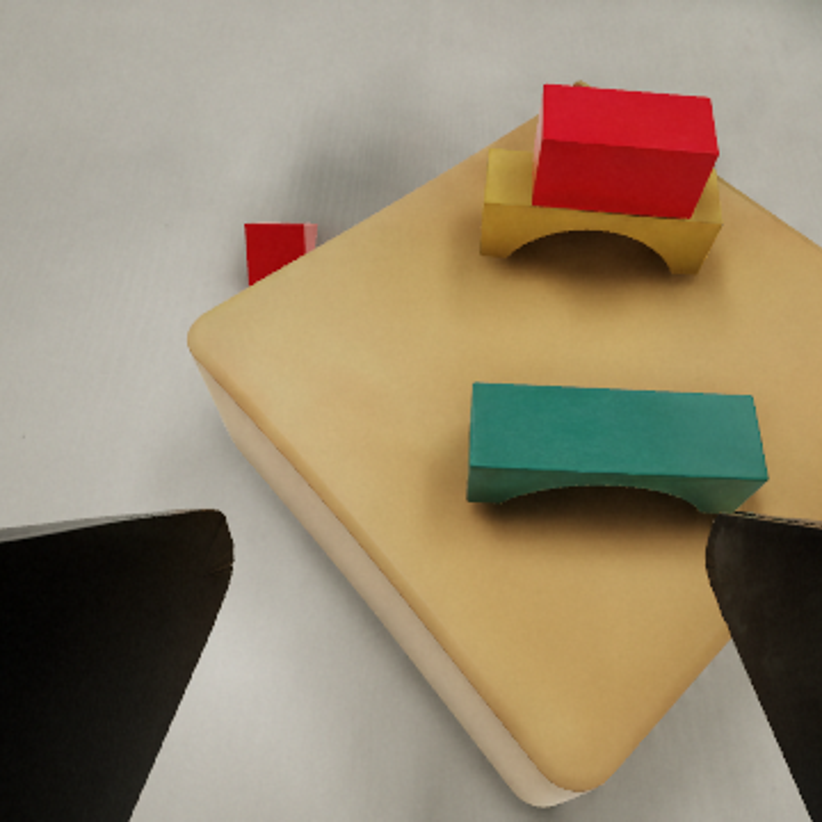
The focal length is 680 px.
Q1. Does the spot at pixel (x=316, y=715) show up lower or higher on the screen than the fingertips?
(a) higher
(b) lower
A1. (b) lower

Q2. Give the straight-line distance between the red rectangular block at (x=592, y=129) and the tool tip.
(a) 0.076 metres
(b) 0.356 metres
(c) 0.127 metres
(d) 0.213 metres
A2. (c) 0.127 metres

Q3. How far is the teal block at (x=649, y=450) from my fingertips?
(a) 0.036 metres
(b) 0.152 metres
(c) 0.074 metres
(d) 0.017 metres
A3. (c) 0.074 metres

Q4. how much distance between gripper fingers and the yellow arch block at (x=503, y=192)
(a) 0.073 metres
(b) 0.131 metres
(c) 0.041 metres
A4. (b) 0.131 metres

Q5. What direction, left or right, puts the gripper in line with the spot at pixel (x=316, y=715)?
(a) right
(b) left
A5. (b) left

